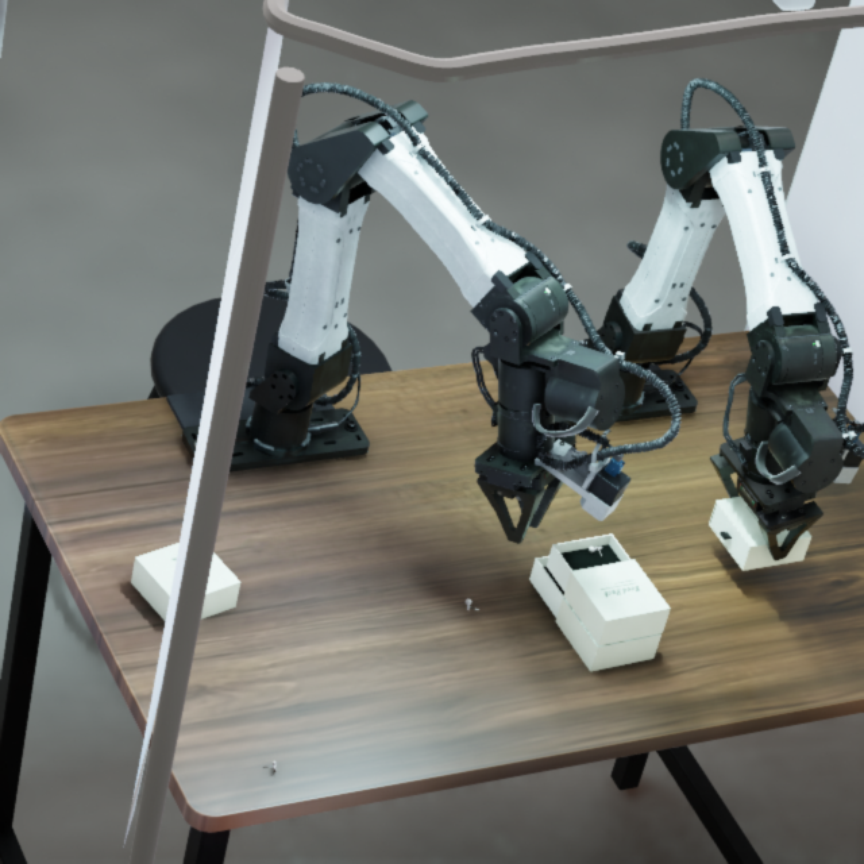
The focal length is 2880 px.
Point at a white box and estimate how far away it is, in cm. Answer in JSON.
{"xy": [616, 614], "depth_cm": 292.0}
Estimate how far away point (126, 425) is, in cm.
311.8
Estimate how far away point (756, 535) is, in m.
3.066
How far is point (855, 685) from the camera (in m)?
3.015
